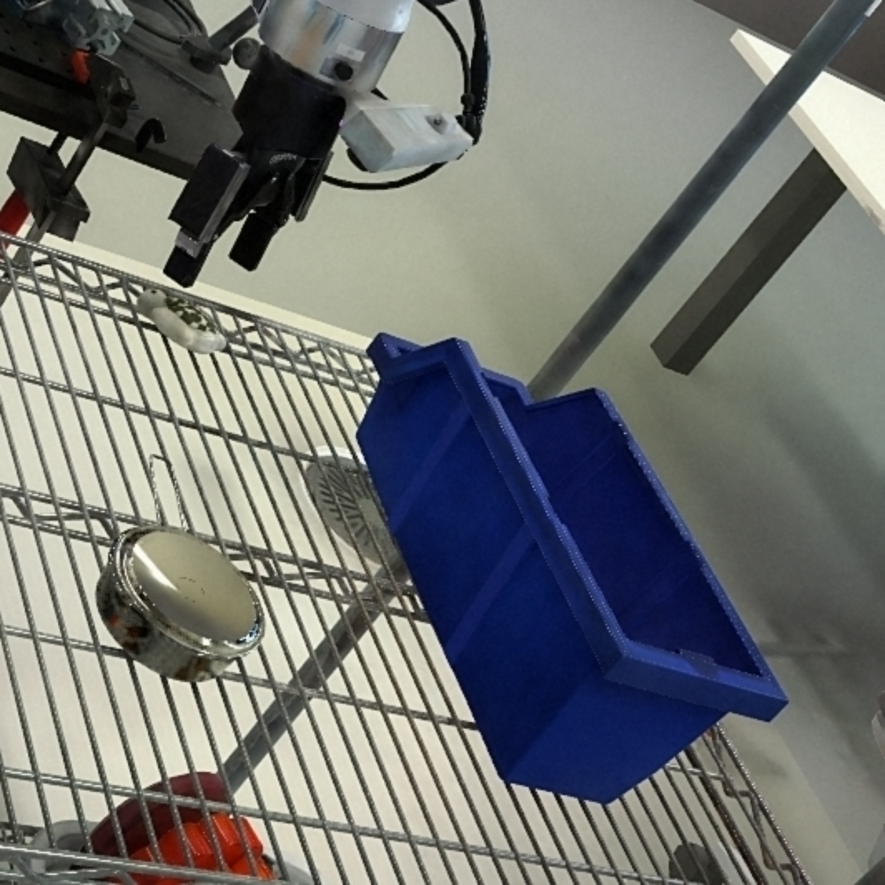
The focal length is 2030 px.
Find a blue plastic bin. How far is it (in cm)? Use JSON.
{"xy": [586, 692], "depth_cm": 117.8}
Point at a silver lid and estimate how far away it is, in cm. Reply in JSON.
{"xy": [167, 589], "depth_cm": 113.8}
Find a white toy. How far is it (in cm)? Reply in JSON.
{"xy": [198, 328], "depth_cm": 141.5}
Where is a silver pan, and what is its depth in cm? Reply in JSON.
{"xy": [185, 659], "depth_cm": 111.3}
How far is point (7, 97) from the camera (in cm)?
151.5
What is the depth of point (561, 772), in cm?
122.7
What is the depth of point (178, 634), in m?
1.11
